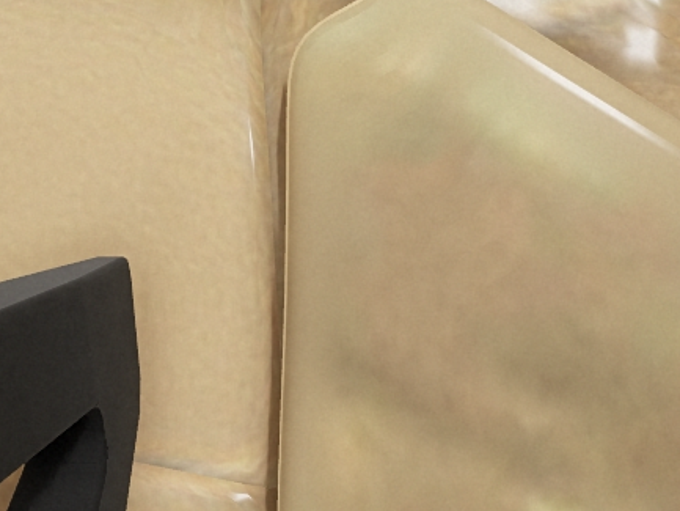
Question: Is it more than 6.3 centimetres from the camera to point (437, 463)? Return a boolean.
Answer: True

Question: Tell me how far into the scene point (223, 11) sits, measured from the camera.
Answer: 11.5 centimetres.

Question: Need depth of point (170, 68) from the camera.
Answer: 11.4 centimetres.

